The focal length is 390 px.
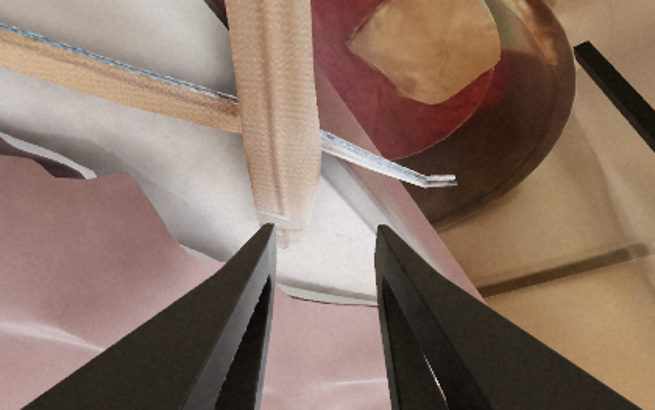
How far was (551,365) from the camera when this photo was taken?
2.17 inches

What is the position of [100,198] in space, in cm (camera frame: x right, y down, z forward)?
(-6.4, -0.2, 10.9)

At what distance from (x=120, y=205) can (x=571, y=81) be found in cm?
69.1

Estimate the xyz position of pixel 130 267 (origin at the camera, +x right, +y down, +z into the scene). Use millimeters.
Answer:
(-58, 18, 116)

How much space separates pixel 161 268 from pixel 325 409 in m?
0.202

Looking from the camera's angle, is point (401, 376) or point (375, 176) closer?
point (401, 376)

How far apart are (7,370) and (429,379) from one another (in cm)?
21.6

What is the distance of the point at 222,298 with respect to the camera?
71mm

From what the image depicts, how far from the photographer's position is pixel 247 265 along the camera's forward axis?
84 millimetres

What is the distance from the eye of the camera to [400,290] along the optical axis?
0.287 feet

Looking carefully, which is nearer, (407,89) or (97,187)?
(97,187)

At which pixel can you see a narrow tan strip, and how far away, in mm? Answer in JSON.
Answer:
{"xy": [195, 100], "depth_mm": 101}

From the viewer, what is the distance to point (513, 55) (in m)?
0.768

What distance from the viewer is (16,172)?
0.348 feet

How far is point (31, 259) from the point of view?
4.42 inches

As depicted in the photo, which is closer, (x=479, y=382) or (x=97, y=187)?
(x=479, y=382)

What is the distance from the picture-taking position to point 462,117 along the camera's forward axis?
903 millimetres

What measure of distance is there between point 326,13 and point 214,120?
0.676 m
